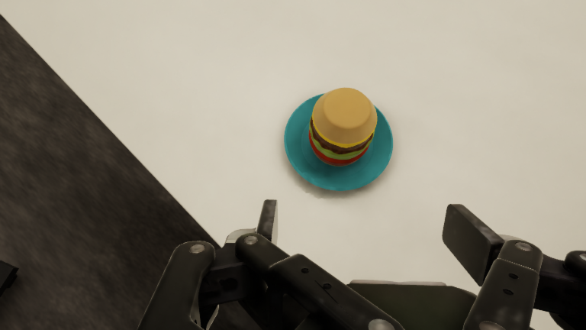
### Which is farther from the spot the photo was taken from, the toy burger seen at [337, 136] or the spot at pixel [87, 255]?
the spot at pixel [87, 255]

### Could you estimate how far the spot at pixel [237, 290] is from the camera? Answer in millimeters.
about 113 millimeters

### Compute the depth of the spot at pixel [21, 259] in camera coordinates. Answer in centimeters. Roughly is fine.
about 103 centimeters

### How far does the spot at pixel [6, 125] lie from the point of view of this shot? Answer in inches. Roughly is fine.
about 48 inches

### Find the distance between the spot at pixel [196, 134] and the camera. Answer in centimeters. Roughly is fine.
about 29 centimeters

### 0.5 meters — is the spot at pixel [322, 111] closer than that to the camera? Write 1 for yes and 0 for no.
1

